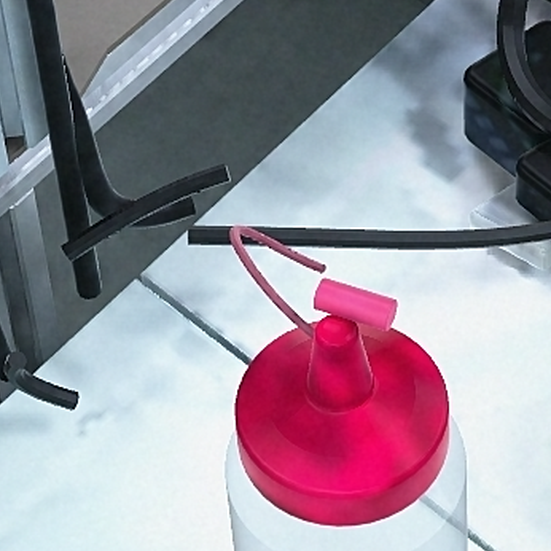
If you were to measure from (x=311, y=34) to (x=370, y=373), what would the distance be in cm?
112.0

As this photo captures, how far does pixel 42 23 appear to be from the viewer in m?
1.01

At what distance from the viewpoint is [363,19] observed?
2.00m

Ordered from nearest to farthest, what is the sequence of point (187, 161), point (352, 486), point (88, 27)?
1. point (352, 486)
2. point (88, 27)
3. point (187, 161)

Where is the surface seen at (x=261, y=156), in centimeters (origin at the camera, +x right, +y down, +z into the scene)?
(-0.7, -6.5, 194.7)

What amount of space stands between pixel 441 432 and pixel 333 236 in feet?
0.64

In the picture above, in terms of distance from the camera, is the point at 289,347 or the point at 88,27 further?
the point at 88,27

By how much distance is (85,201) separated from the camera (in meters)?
1.08

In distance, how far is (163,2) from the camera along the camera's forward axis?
1.09 meters

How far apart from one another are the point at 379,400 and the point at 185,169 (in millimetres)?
1062

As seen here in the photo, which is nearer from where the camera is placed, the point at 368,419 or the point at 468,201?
the point at 368,419

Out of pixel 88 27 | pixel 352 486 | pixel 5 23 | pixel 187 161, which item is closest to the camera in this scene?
pixel 352 486

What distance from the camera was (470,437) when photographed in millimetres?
1086

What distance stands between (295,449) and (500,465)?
0.669ft

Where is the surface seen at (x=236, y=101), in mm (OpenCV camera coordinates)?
(-22, -96, 1970)

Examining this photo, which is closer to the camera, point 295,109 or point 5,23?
point 5,23

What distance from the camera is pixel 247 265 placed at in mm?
892

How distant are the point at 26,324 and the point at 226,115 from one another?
812 millimetres

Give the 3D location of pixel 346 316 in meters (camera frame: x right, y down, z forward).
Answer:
(0.017, 0.010, 0.871)

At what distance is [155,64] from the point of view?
1121 millimetres

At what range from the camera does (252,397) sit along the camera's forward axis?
89.8cm

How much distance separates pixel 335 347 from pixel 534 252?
0.26 m

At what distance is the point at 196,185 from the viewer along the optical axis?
3.526ft
